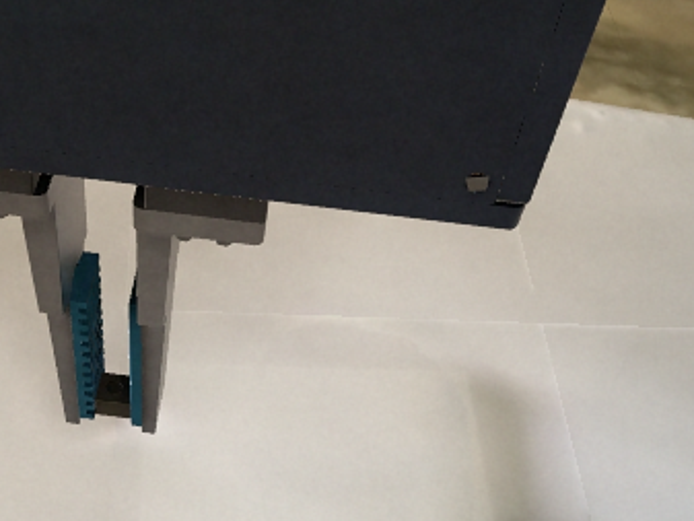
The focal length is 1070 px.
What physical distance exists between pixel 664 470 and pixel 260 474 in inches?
4.84

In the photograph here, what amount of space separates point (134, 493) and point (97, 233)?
10.7 cm

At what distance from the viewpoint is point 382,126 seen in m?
0.18

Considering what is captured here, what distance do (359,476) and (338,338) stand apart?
53 millimetres

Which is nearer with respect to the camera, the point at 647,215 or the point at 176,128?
the point at 176,128

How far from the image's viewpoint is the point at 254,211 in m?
0.20

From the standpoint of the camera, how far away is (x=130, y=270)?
35.8 centimetres

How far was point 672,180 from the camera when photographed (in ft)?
1.41

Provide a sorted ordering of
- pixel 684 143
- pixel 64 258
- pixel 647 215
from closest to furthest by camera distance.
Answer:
pixel 64 258, pixel 647 215, pixel 684 143

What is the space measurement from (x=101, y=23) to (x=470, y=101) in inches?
2.39

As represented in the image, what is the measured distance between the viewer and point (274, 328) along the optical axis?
1.145ft

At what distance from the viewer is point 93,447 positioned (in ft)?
1.01

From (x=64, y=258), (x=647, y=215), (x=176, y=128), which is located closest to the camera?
(x=176, y=128)

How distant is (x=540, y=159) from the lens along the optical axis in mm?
187

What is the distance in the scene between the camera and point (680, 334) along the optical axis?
1.223 feet

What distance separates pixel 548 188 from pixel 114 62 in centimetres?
26.7

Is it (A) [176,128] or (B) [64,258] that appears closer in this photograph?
(A) [176,128]

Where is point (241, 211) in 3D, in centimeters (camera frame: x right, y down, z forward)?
(-2.0, -0.9, 20.1)

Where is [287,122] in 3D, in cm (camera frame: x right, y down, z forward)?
(-1.0, -2.3, 18.3)

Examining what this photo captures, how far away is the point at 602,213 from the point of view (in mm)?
411

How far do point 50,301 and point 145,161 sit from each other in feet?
0.18

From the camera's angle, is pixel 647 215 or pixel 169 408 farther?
pixel 647 215

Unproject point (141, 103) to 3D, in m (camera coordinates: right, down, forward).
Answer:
(-0.035, -0.027, 0.181)
